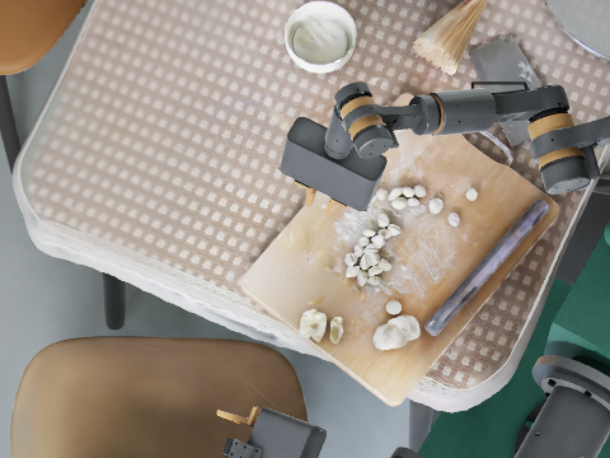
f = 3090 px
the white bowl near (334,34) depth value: 467 cm
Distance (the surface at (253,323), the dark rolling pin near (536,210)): 45 cm
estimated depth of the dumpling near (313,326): 449 cm
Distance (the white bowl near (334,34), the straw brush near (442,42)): 17 cm
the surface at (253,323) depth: 454 cm
